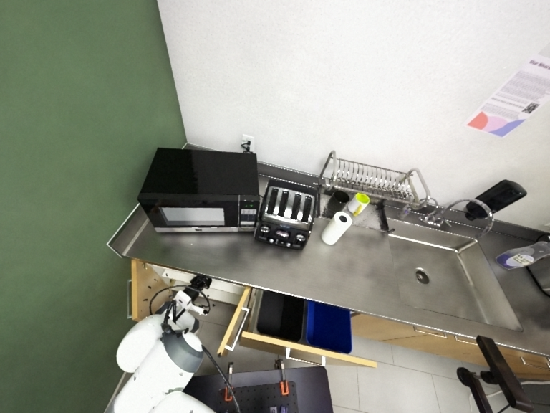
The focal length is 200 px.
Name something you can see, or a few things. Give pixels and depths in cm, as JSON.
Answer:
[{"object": "black microwave oven", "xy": [226, 181], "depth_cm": 90.1}, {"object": "white paper towel roll", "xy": [329, 231], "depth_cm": 103.8}, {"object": "soap bottle", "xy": [536, 252], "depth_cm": 107.1}, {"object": "metal dish rack", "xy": [377, 214], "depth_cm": 124.0}]

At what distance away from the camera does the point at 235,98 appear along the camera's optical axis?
1.016 metres

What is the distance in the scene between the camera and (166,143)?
106.6 centimetres

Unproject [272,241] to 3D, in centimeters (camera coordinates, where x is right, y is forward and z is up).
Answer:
(-1.3, 101.2, -18.0)

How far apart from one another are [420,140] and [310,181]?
614mm

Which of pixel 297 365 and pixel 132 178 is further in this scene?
pixel 297 365

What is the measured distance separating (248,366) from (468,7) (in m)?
2.101

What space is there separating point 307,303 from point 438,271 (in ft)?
3.105

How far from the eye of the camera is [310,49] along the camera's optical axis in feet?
2.650

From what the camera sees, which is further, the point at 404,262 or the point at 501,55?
the point at 404,262

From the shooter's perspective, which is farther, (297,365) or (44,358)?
(297,365)

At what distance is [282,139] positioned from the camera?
3.766 feet

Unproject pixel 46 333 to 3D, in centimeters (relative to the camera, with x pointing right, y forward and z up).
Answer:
(-75.7, 66.3, -41.9)

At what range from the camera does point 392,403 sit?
1.418 metres

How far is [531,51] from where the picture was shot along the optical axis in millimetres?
700

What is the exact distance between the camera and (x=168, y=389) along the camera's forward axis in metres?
0.425

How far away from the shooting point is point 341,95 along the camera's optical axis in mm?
918

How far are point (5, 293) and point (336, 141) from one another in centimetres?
132.7
